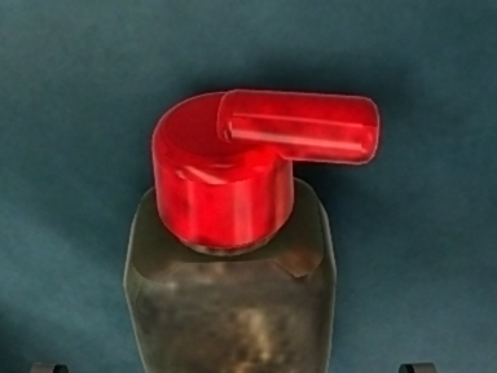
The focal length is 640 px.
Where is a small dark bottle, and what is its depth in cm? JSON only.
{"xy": [236, 299], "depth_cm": 12.7}
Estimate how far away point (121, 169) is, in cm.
14.7
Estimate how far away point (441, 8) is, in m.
0.12
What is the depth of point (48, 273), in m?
0.17
